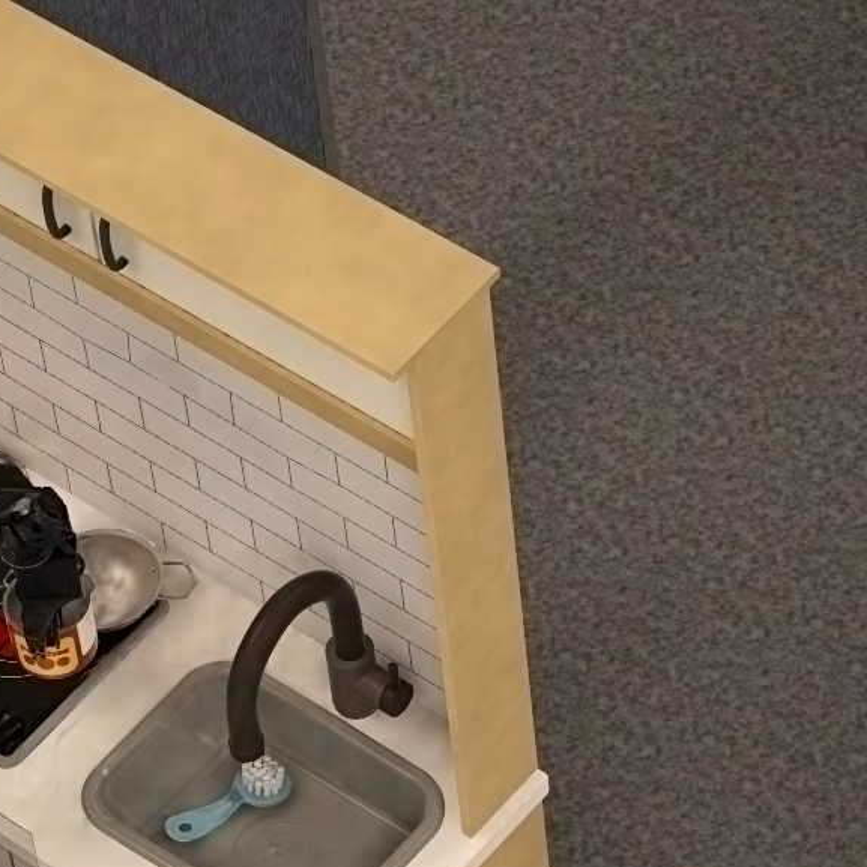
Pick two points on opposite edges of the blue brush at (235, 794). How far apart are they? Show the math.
Physical span ≈ 10.0 cm
Edge pixels: (165, 825), (286, 772)
Span in pixels = √((286 - 165)² + (825 - 772)²) = 132 px
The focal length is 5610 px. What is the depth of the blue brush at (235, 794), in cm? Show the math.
Depth = focal length · physical span / span in pixels = 5610 · 10.0 / 132 = 425.0 cm
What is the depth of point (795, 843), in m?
4.88
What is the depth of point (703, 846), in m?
4.89
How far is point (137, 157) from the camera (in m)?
3.83
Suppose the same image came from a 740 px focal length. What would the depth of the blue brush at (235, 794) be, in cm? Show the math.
Depth = focal length · physical span / span in pixels = 740 · 10.0 / 132 = 56.1 cm
